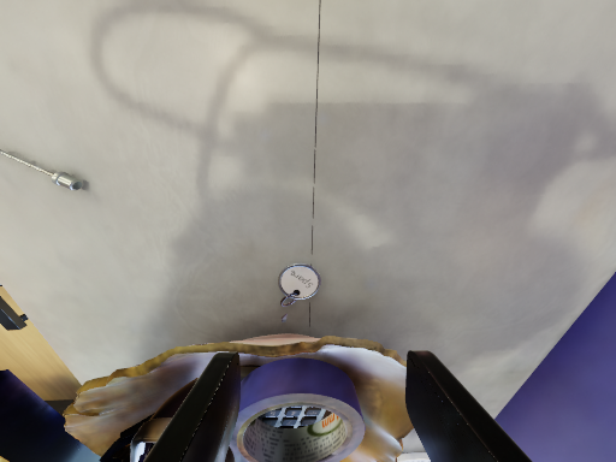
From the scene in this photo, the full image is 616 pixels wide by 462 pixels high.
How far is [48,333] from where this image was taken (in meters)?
0.157

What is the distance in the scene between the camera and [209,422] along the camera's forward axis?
0.041 meters

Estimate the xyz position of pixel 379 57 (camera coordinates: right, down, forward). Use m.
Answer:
(0.033, -0.080, 0.087)

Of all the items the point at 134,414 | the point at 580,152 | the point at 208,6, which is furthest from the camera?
the point at 134,414

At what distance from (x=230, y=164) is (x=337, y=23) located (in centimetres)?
8.0

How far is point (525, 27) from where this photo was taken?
0.084m

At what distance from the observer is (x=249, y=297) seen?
144 millimetres

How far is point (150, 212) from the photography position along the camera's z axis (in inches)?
4.55

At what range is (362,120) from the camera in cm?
9.7

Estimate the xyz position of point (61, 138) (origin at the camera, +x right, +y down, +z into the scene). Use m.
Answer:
(-0.128, -0.048, 0.099)

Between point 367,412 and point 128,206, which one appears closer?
point 128,206

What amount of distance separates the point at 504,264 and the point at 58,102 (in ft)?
0.912

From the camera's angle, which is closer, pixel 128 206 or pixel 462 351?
pixel 128 206

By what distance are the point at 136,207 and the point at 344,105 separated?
132 millimetres

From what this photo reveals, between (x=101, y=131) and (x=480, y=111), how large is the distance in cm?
19.4

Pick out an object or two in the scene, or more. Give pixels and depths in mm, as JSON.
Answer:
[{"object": "round white tag", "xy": [292, 278], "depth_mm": 135}, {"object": "thin metal rod", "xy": [67, 182], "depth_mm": 101}]

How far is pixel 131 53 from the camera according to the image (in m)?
0.085

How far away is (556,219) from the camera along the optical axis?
0.121 m
